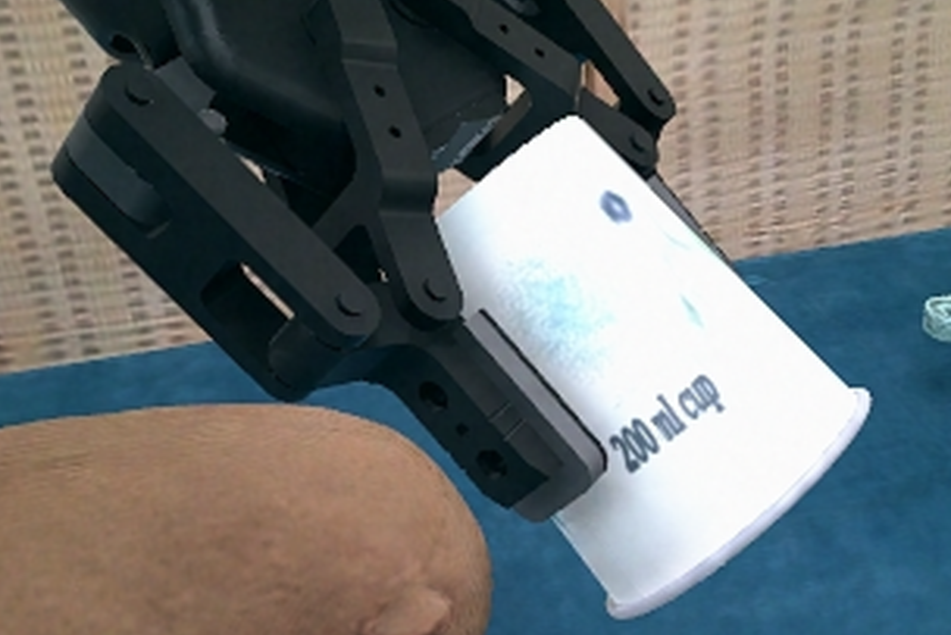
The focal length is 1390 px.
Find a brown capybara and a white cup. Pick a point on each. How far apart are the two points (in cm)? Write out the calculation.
Brown capybara: at (123, 630), depth ≈ 40.1 cm
White cup: at (658, 380), depth ≈ 25.4 cm
Difference across the image ≈ 16.3 cm
Depth difference = 40.1 - 25.4 = 14.7 cm
Distance = √(difference across the image² + depth difference²) = √(16.3² + 14.7²) = 21.9 cm
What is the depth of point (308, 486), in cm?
43.1
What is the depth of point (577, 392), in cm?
25.5
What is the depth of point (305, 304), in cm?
22.6
